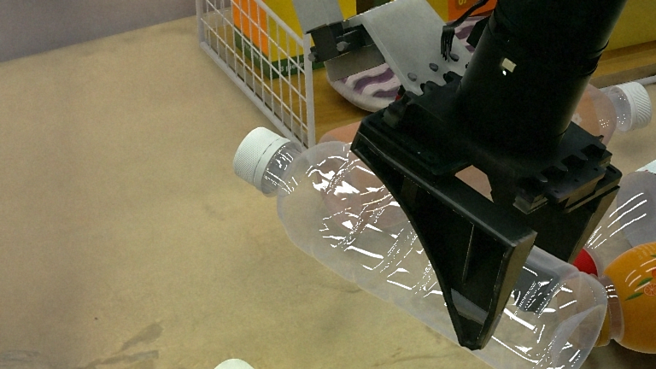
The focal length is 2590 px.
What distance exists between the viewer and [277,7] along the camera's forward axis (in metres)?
1.723

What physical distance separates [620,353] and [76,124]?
1.458 feet

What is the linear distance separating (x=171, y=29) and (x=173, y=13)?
0.052 ft

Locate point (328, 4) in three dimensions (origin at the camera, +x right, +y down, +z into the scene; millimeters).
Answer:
(0, -90, 1291)

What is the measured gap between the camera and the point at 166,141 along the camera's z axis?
170.7 centimetres

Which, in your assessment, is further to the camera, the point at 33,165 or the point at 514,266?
the point at 33,165

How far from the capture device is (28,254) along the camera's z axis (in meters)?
1.588

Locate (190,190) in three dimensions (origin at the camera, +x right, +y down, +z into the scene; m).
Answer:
(-0.087, 0.004, 1.650)

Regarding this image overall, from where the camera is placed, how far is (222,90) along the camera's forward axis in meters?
1.768

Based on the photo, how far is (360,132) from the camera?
126.3 cm

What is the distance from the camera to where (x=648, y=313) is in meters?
1.433

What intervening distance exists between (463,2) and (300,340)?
1.311 ft

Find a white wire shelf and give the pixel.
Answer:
[301, 100]

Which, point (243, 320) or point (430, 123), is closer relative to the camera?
point (430, 123)

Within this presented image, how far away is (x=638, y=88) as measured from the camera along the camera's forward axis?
64.92 inches

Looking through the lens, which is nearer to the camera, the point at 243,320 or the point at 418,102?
the point at 418,102

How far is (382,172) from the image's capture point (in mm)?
1268

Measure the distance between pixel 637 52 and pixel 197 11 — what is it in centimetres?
30.7
